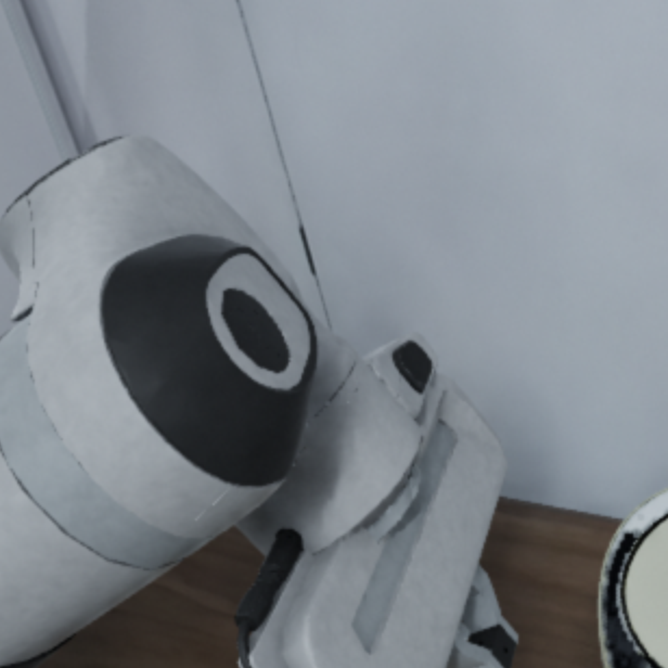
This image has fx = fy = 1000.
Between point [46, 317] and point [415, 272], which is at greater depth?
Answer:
point [415, 272]
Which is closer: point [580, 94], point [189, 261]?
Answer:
point [189, 261]
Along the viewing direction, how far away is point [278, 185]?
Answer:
about 32.9 inches
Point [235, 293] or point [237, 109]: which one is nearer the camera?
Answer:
point [235, 293]
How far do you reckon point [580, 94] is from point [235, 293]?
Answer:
about 15.9 inches
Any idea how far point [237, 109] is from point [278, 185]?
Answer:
about 2.7 inches
